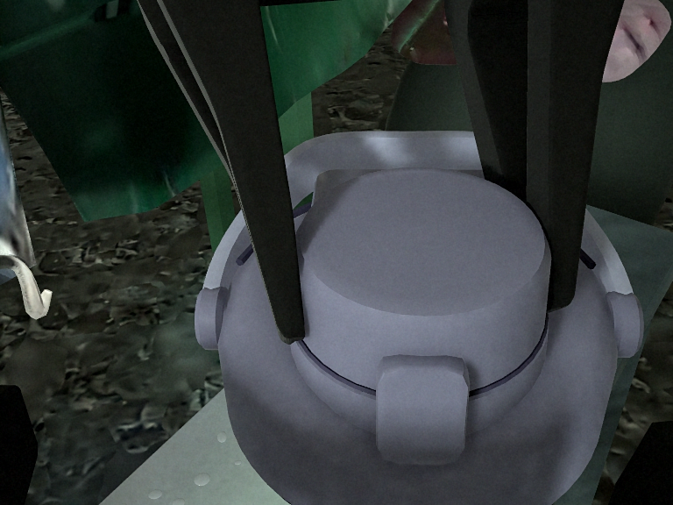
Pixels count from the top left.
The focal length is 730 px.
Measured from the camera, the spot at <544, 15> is 101 mm away.
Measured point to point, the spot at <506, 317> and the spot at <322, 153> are 74 mm apart.
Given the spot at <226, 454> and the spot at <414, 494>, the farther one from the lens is the spot at <226, 454>.
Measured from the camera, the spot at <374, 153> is 158 mm away.
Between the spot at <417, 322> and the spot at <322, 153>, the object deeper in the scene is the spot at <322, 153>.
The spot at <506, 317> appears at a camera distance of 94 mm.
